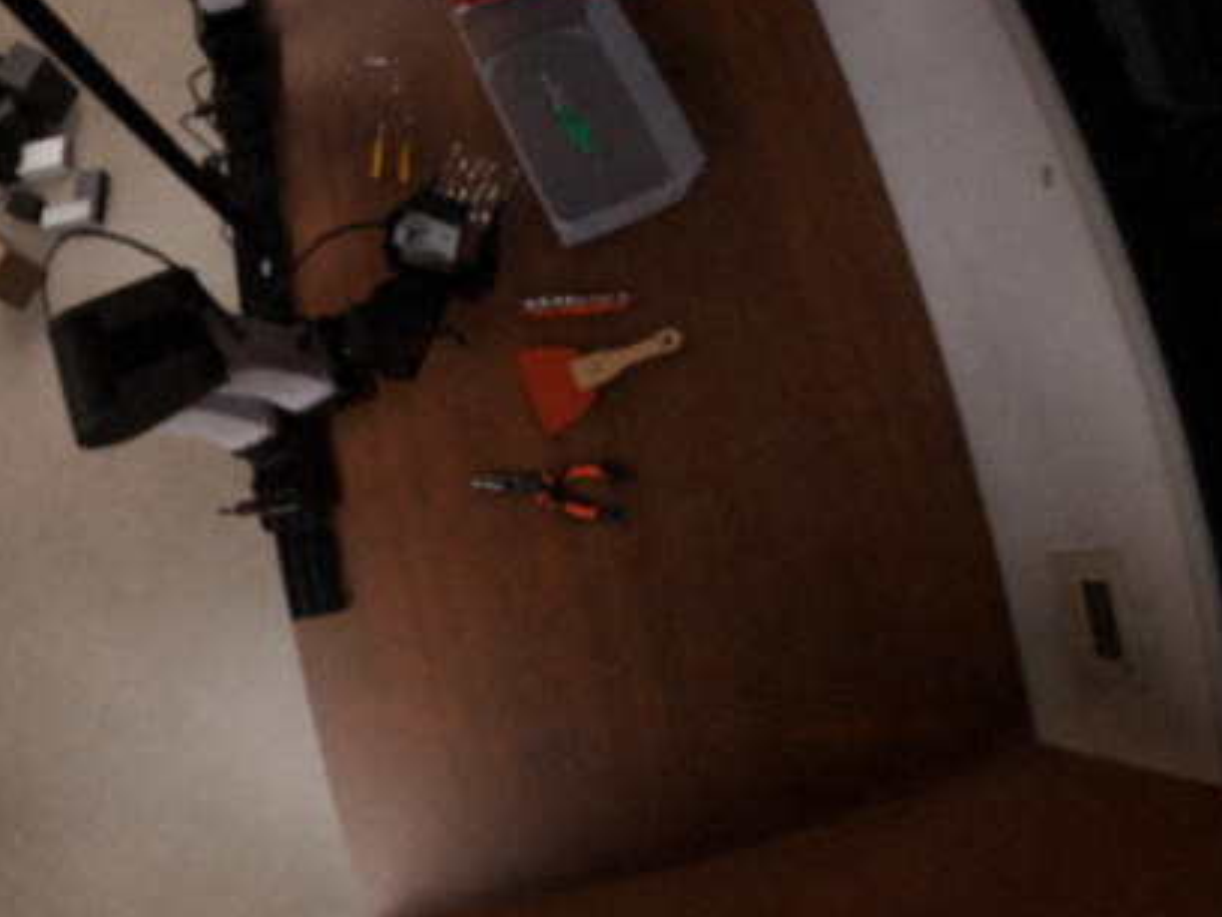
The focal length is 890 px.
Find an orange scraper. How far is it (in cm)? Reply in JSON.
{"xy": [570, 373], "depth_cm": 98.7}
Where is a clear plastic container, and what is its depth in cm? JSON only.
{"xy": [585, 25], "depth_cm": 111.0}
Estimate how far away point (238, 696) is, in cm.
158.6
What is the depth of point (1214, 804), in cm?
53.3
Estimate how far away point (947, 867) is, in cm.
64.3
